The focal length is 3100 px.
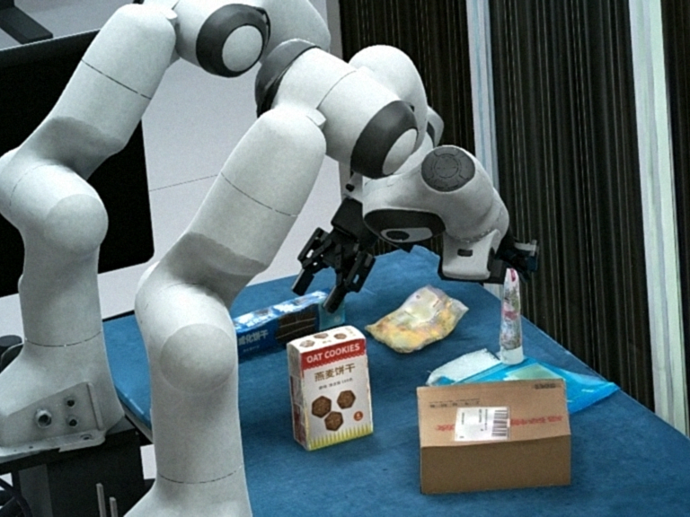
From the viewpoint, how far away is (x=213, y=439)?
3.851 meters

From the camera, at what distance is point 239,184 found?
3754mm

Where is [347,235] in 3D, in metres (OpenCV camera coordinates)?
(0.003, -0.034, 4.636)

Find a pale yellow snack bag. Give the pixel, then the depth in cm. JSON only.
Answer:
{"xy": [423, 317], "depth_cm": 459.5}

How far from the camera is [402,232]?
4189 millimetres

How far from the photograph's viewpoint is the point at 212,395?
12.451ft

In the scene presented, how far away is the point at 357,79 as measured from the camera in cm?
381.4

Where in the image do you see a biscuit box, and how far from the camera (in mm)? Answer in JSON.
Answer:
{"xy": [335, 364], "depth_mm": 4248}

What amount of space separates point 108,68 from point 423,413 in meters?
0.632

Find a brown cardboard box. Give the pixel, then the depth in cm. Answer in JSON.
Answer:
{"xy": [451, 422], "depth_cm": 415.7}

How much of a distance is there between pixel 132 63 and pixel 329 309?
1.942 feet

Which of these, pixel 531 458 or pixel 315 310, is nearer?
pixel 531 458

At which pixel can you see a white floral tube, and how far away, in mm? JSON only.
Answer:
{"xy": [511, 294], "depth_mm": 4432}

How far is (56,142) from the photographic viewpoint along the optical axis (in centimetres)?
425.3

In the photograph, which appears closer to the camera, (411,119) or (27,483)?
(411,119)

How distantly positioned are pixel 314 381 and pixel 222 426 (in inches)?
15.99

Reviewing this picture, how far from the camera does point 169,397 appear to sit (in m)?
3.803

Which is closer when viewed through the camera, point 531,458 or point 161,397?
point 161,397

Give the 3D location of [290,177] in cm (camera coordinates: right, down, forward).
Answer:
(-6.6, -9.8, 374.7)

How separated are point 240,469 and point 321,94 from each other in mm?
489

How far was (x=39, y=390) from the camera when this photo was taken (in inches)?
169.28
